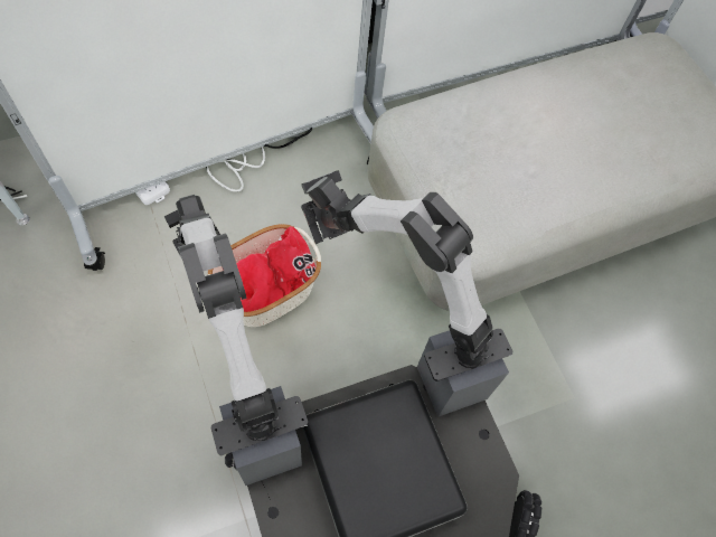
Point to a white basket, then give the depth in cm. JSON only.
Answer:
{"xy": [258, 316], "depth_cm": 185.1}

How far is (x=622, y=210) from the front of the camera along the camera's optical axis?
178.6 centimetres

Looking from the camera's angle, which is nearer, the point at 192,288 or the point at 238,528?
the point at 192,288

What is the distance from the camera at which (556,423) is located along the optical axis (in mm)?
1876

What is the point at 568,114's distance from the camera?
74.06 inches

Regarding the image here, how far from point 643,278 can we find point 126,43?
1640mm

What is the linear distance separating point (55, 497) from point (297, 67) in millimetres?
1337

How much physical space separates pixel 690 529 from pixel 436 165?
1176mm

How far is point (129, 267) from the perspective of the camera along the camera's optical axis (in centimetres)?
201.5

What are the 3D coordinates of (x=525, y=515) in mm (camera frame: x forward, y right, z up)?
(1615, 403, -595)

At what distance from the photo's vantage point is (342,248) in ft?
6.856

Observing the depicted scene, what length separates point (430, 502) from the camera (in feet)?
5.009

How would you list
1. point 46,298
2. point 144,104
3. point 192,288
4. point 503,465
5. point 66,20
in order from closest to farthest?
point 192,288, point 66,20, point 503,465, point 144,104, point 46,298

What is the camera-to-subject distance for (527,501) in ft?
5.371

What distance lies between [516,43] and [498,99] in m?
0.519

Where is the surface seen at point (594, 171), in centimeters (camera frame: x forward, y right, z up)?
(179.5, 63.4, 25.9)

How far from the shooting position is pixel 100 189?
2.000m

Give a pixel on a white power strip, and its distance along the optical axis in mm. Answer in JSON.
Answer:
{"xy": [158, 191], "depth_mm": 2106}

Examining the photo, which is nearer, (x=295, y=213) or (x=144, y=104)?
(x=144, y=104)
